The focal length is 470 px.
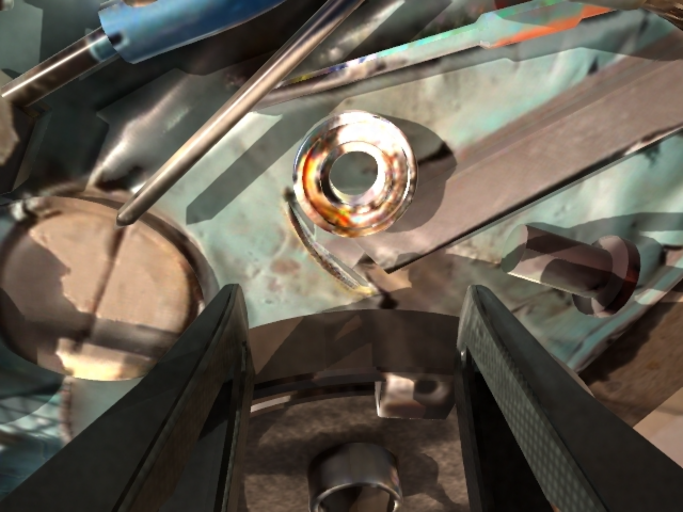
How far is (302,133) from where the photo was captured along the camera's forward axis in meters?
0.131

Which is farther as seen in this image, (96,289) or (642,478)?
(96,289)

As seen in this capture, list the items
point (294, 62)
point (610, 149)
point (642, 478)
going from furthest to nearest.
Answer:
point (610, 149), point (294, 62), point (642, 478)

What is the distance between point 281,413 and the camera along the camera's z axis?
0.551 ft

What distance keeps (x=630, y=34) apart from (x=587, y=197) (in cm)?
4.7

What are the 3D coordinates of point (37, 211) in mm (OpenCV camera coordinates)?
(-86, -13, 133)

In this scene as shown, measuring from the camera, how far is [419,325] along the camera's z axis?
0.123m

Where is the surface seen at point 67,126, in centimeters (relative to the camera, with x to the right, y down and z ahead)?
(-7.4, -3.5, 12.6)

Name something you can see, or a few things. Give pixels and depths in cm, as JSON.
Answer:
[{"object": "small steel bearing", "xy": [372, 212], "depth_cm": 12.8}, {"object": "grey flat steel bar", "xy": [556, 154], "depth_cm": 13.3}]

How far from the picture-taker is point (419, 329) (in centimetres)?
12.2

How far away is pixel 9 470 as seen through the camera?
0.208m

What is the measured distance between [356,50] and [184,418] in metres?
0.096

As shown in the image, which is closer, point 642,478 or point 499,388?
point 642,478

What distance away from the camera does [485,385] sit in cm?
9.6

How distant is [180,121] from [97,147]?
0.025 metres

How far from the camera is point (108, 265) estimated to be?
144 millimetres

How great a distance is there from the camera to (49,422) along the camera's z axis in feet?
0.630

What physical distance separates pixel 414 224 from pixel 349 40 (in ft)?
0.180
